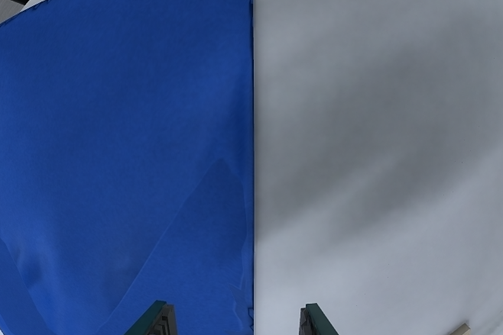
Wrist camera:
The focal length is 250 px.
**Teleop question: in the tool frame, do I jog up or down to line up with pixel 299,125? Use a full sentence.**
For pointing at pixel 299,125, the required vertical shift in gripper coordinates is up.

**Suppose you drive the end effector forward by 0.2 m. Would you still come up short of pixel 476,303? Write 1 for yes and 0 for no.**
0

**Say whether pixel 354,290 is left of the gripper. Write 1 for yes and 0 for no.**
0

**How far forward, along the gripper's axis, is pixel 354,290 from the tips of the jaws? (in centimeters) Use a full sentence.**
Along the tool axis, pixel 354,290 sits beyond the tool tip by 7.2 cm.

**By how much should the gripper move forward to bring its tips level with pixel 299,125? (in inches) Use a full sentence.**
Along the gripper's pointing direction, pixel 299,125 lies ahead of the fingertips by 1.7 in.

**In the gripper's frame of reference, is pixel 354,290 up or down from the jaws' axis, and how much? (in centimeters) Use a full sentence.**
The up/down offset of pixel 354,290 from the tool axis, in the gripper frame, is 2.2 cm down.

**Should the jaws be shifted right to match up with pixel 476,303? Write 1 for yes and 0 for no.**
1

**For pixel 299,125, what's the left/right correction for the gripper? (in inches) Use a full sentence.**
The lateral offset of pixel 299,125 from the gripper fingertips is 1.2 in right.

